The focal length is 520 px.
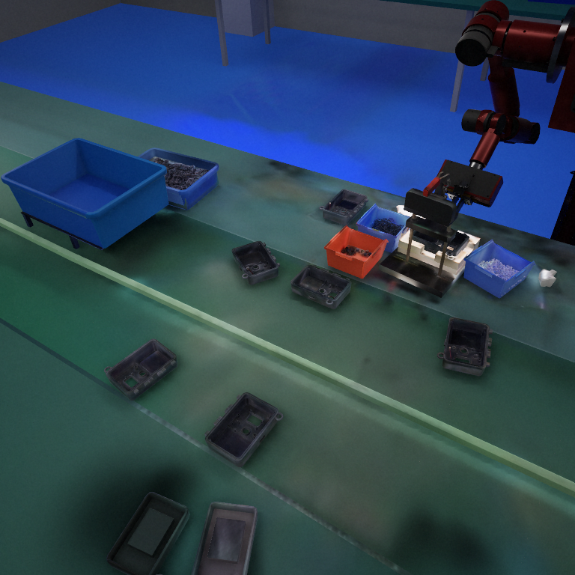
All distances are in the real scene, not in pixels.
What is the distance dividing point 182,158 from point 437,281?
3.243 ft

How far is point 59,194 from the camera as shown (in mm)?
1697

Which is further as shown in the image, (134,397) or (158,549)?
(134,397)

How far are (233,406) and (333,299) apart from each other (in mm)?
385

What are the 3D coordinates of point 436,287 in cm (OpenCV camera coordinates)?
(38.3, -0.1, 133.9)

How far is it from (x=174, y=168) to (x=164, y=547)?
125.8 cm

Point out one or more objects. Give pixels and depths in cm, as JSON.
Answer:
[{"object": "blue crate", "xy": [87, 174], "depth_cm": 178.9}, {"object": "dark grey housing", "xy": [465, 341], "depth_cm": 122.2}, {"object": "black press", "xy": [415, 261], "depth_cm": 141.8}]

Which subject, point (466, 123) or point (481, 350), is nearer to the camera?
point (481, 350)

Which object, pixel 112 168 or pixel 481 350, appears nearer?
pixel 481 350

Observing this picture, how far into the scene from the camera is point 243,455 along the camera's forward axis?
3.263 ft

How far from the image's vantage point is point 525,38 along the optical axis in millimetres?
1303

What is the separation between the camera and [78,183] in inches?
68.57

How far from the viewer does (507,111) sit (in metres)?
1.587

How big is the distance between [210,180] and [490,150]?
876mm

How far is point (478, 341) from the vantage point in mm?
1220

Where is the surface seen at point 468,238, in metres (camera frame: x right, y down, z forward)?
(0.489, -0.133, 1.406)

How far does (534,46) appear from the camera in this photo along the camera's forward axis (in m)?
1.298

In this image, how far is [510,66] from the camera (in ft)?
4.463
